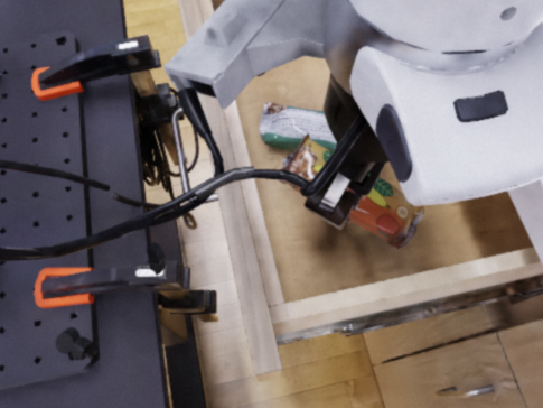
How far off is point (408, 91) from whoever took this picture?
about 18.4 centimetres
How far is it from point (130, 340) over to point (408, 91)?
about 25.5 centimetres
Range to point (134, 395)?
about 31.3 centimetres
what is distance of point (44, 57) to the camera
about 41.1 centimetres
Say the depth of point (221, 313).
about 110.8 centimetres
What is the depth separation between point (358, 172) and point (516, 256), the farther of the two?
about 6.5 centimetres
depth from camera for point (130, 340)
about 32.7 centimetres
